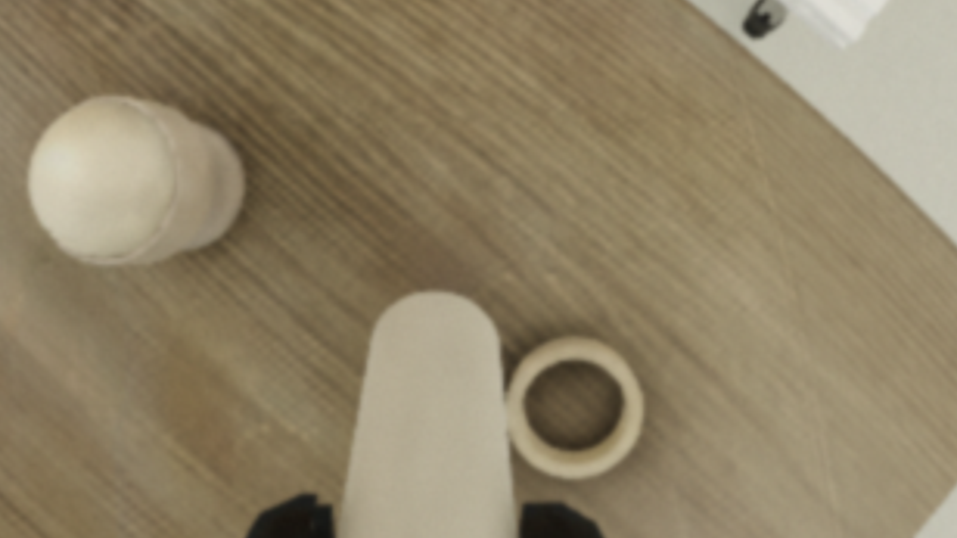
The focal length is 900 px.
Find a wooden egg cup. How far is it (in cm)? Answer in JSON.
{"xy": [197, 166], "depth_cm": 23.7}
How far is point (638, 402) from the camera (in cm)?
26.1
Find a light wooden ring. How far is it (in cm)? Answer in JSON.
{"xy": [579, 468], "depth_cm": 26.6}
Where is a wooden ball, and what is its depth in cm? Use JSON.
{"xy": [97, 150], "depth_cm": 21.0}
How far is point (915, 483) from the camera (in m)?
0.27
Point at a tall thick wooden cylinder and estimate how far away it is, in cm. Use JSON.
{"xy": [433, 390], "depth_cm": 16.0}
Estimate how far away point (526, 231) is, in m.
0.28
